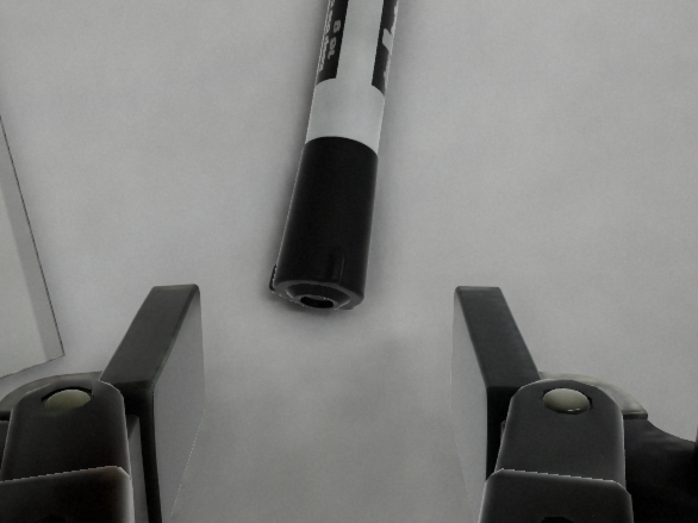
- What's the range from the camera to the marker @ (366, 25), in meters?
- I'd say 0.204 m.
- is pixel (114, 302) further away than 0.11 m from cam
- yep
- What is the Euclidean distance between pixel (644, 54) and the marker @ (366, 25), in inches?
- Roughly 2.7 in in a straight line.
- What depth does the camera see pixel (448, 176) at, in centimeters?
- I'd estimate 21.0 cm.
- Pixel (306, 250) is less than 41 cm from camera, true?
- yep
